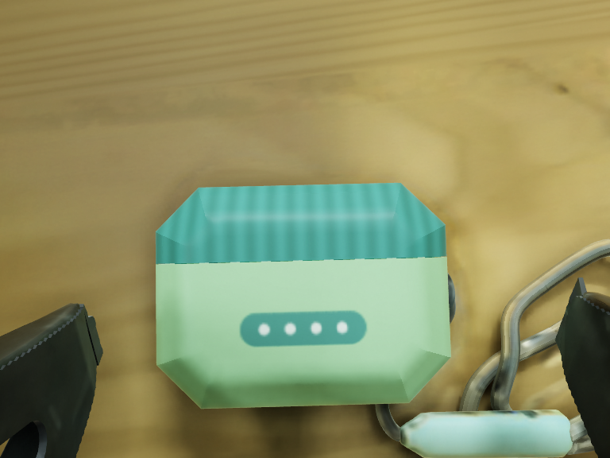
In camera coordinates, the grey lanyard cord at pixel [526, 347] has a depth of 10.9 cm.
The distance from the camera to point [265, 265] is 9.1 cm.
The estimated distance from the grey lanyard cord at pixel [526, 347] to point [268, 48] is 9.4 cm.
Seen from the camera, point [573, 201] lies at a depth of 11.4 cm.
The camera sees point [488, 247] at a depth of 11.4 cm.
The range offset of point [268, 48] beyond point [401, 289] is 2.5 cm.
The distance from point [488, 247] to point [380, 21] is 6.1 cm.
